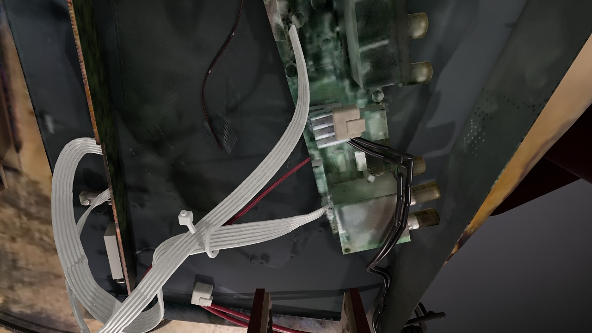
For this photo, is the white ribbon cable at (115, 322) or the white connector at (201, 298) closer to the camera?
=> white ribbon cable
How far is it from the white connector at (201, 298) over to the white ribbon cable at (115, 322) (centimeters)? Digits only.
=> 11.6
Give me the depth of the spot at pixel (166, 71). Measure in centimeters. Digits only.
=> 12.6
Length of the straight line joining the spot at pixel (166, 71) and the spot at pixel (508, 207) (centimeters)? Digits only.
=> 96.2
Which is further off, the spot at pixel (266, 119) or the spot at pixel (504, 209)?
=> spot at pixel (504, 209)
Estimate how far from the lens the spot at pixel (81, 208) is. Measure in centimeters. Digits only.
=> 16.4
